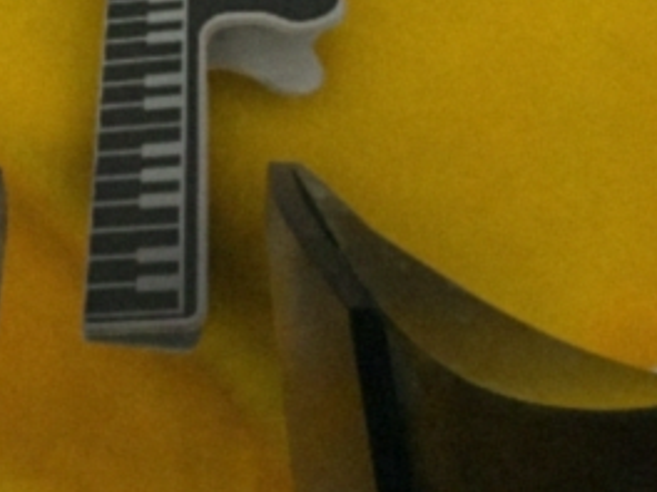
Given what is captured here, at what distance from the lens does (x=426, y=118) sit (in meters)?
0.18

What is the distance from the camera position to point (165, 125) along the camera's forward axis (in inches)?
5.77

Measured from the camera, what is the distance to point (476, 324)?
0.09m

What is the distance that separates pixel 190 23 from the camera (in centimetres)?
15.5

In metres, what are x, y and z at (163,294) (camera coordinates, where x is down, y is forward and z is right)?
(0.007, 0.134, -0.024)

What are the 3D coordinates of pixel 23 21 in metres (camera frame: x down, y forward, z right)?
(-0.042, 0.162, -0.057)

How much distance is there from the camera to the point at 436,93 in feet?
0.60

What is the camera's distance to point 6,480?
194mm

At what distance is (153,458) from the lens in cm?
18.4

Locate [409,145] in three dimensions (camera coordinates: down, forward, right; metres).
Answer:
(-0.020, 0.178, 0.015)

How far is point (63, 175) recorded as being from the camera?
16.1 cm

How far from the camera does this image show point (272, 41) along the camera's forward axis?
0.572 ft
